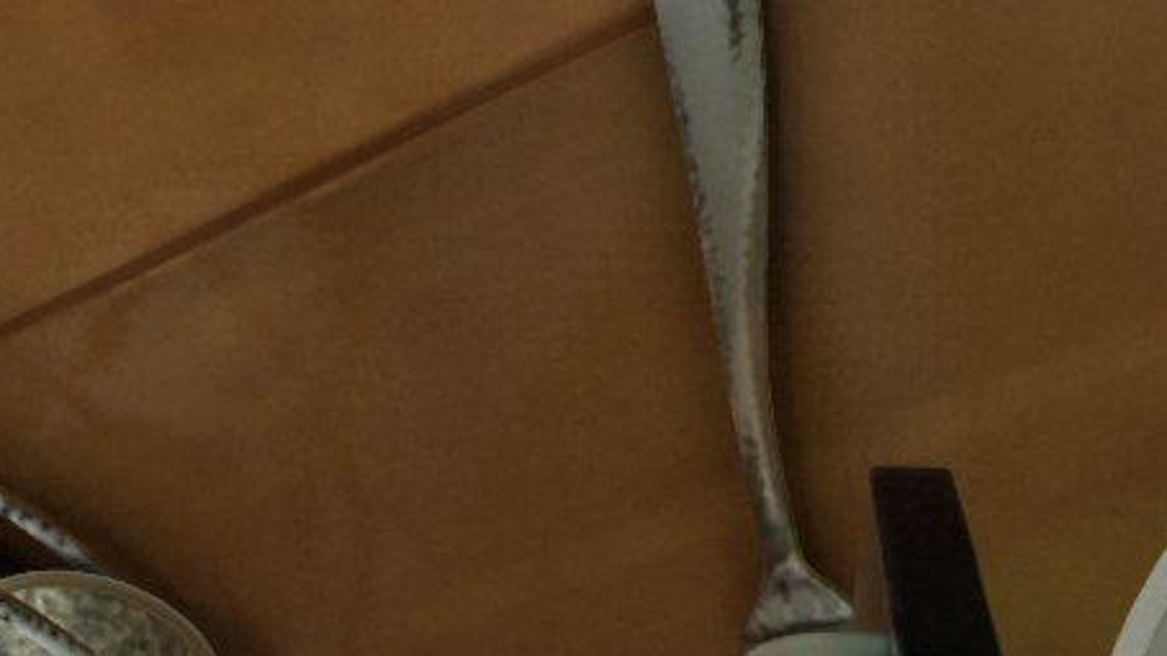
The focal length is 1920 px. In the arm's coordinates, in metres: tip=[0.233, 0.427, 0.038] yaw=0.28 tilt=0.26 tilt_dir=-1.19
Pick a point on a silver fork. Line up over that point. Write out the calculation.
Silver fork: pixel (721, 52)
Spot straight below the gripper: (976, 73)
Offset right in the image ≈ -0.033 m
Offset up in the image ≈ 0.005 m
Image right, in the arm's axes = (cos(yaw), sin(yaw)) = (cos(0.28), sin(0.28)) = (0.961, 0.276)
Image up, in the arm's axes = (-sin(yaw), cos(yaw)) = (-0.276, 0.961)
Move = offset right × image right + offset up × image up = -0.033 × (0.961, 0.276) + 0.005 × (-0.276, 0.961) = (-0.033, -0.004) m
Goal = tip + move = (0.233, 0.427) + (-0.033, -0.004) = (0.200, 0.423) m
Distance to move = √((-0.033)² + (-0.004)²) = 0.033 m
Lined up before the move (within 0.02 m)? 0.033 ≥ 0.02, so no
